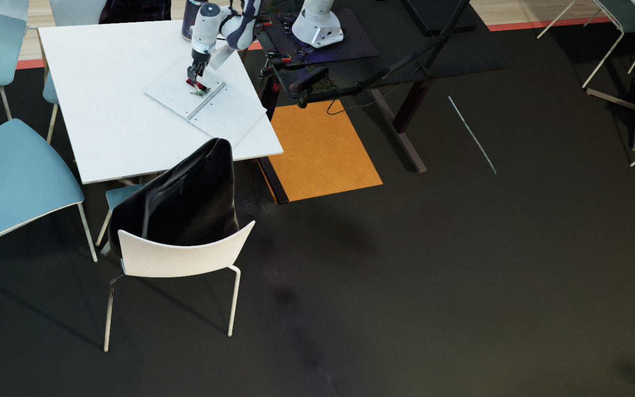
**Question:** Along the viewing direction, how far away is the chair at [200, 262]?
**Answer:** 239 cm

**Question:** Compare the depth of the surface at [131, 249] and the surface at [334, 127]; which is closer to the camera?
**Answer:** the surface at [131, 249]

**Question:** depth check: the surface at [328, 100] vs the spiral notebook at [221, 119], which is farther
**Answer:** the surface at [328, 100]

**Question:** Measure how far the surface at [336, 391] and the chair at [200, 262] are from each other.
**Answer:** 94 cm

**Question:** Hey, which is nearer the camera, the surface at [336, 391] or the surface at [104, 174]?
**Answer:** the surface at [104, 174]

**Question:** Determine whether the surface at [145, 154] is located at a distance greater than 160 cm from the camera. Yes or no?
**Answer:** yes

